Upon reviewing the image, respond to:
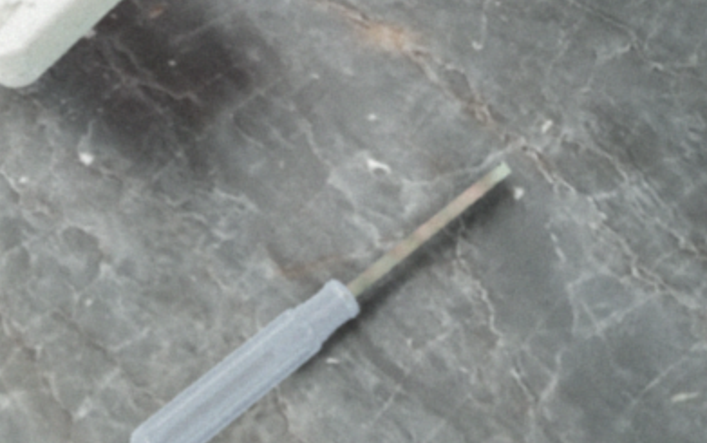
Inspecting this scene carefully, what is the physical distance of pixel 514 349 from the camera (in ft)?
1.305

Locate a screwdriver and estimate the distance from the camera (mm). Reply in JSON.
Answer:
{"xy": [250, 371], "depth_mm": 379}

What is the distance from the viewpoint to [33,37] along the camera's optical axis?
1.217 feet

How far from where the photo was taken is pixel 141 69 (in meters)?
0.457

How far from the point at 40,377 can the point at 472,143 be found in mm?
157

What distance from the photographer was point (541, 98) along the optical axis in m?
0.450

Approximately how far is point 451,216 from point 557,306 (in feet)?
0.144

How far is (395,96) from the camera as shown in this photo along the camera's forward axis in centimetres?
45.0

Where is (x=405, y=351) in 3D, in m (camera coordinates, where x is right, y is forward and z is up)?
(0.016, 0.398, -0.040)

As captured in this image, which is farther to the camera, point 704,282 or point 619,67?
point 619,67

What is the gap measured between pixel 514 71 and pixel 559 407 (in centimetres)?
12.8

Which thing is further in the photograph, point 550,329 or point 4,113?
point 4,113

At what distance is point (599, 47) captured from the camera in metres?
0.462

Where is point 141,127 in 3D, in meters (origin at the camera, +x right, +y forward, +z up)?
(-0.070, 0.443, 0.031)

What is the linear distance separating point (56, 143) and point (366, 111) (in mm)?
102

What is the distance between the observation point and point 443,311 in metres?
0.405

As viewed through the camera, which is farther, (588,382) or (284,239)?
(284,239)

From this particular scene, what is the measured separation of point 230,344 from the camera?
1.310 feet
